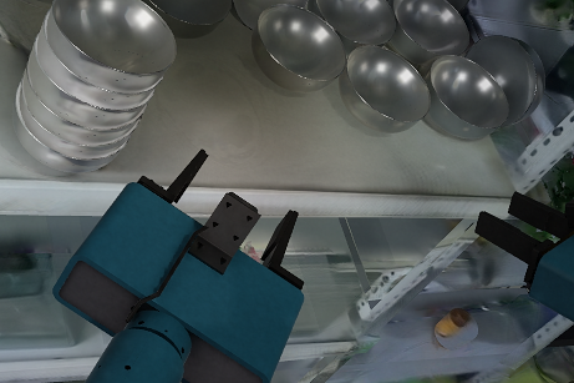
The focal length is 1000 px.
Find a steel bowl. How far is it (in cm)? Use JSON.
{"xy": [321, 56], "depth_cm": 120.3}
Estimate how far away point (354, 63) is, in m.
1.211
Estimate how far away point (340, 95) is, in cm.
118.3
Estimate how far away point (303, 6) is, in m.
1.221
